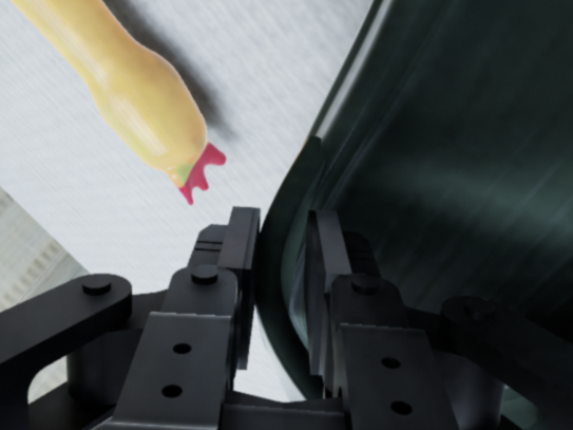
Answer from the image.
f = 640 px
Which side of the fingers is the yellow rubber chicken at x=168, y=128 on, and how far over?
Left by 1.8 in.

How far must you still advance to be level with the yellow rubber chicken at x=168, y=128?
3.8 in.

